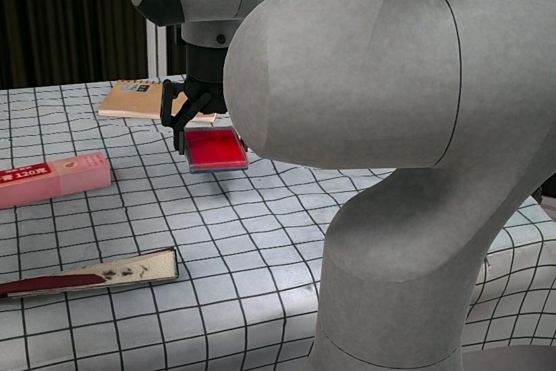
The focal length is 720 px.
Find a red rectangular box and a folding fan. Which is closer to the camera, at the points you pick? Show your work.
Red rectangular box: at (205, 144), depth ~ 101.5 cm
Folding fan: at (135, 269), depth ~ 82.7 cm
Depths: 82.7 < 101.5
Closer to the camera: folding fan
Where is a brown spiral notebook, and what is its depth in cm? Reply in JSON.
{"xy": [119, 99], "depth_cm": 129.7}
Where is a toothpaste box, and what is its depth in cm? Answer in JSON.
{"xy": [86, 167], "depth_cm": 102.1}
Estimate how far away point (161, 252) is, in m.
0.838
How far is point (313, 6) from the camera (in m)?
0.400
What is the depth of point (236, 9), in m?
0.799
